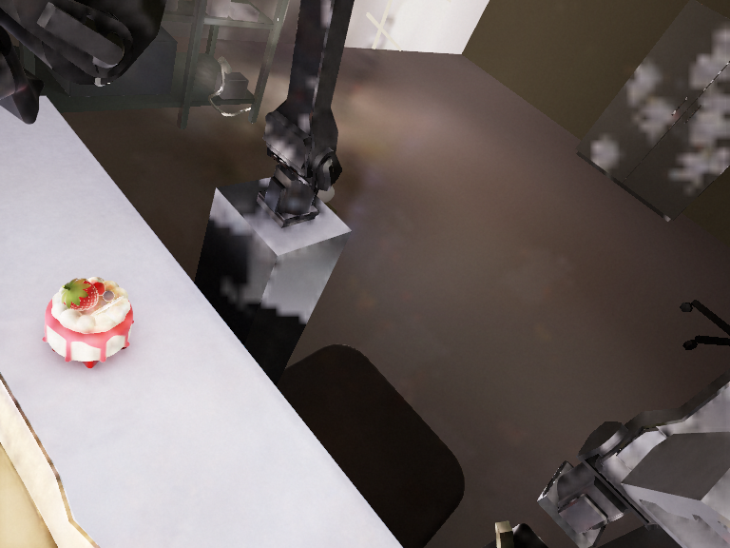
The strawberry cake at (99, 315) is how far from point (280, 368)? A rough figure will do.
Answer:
~22 in
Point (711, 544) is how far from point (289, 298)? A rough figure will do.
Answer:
~24 in
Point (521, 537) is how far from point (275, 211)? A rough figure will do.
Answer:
~23 in
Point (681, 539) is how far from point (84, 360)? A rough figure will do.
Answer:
~16 in
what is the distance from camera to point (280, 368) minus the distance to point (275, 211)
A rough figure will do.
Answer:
~11 in
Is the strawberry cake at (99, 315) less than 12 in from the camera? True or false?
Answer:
False
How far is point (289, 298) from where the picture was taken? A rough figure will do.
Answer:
~29 in
